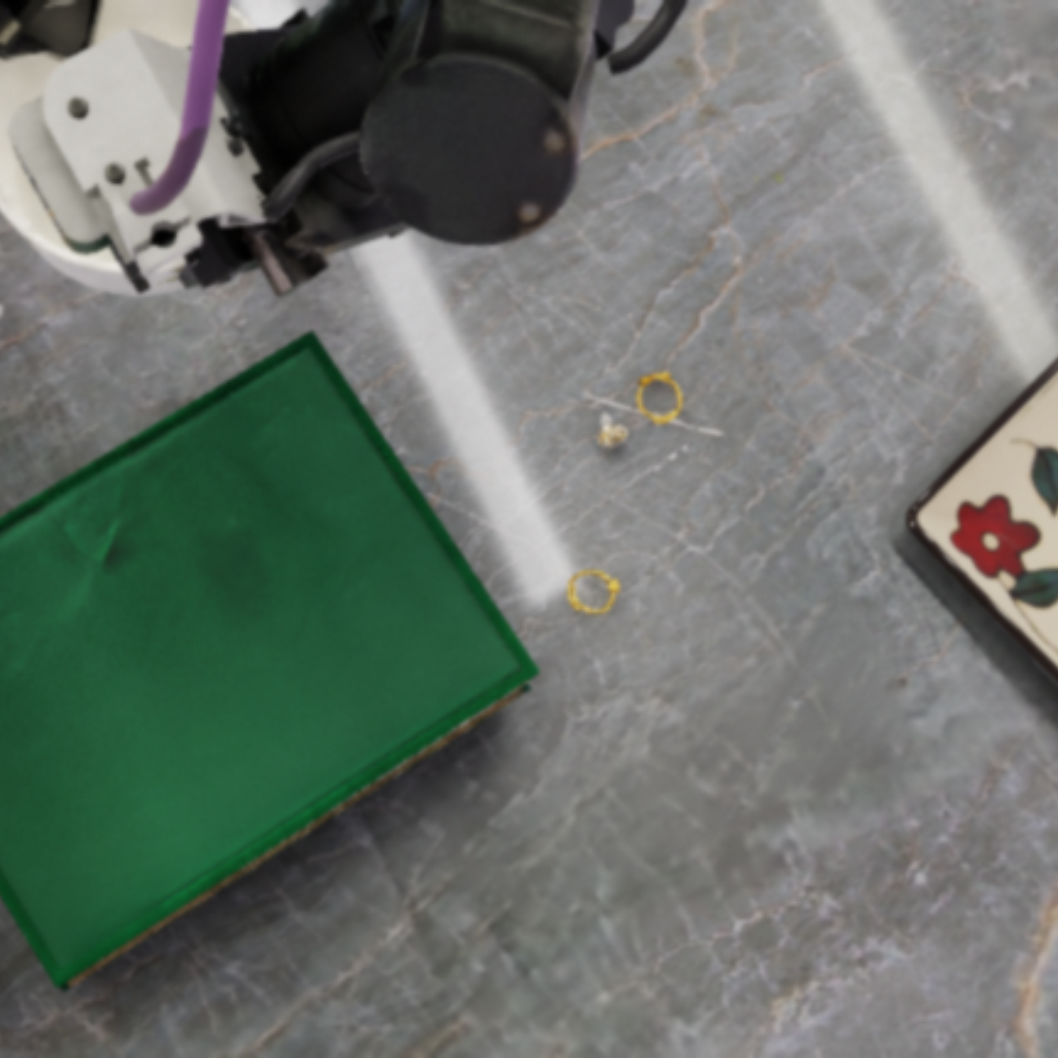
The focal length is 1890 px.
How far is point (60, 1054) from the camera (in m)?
0.806
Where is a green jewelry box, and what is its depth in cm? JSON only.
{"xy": [157, 635], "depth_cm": 75.7}
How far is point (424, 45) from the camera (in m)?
0.470
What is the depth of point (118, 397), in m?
0.867
